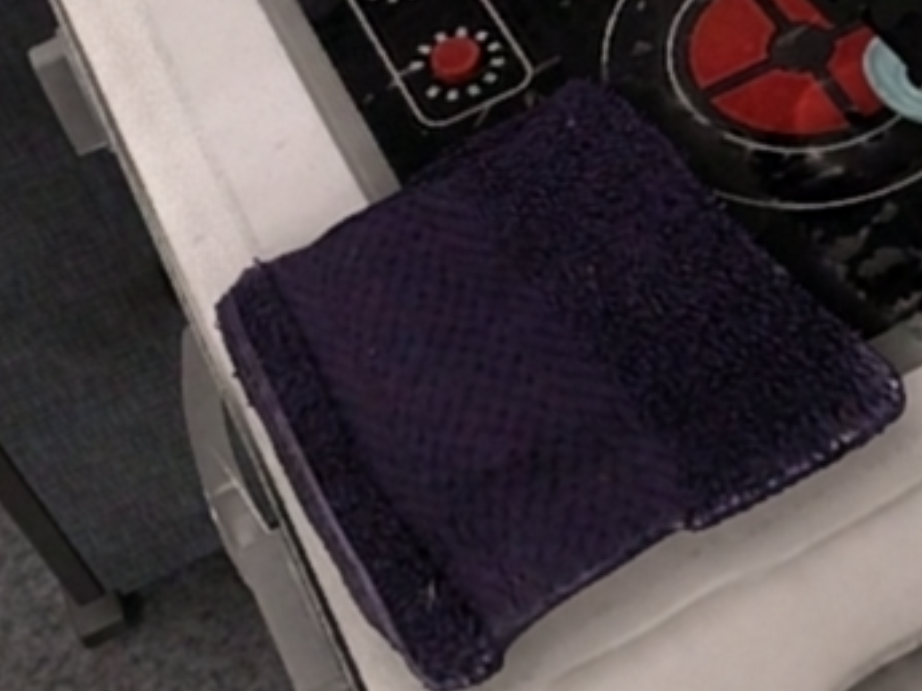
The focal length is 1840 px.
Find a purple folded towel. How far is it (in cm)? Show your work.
Pixel: (617, 336)
Endpoints: (303, 511), (747, 233)
Size in pixels = √((747 - 303)² + (511 - 233)²) = 524 px
Physical size ≈ 10.3 cm
Distance from the camera = focal length × physical size / size in pixels = 1840 × 10.3 / 524 = 36.2 cm
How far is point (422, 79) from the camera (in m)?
0.434
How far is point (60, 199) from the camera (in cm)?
82.5
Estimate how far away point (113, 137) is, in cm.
39.6
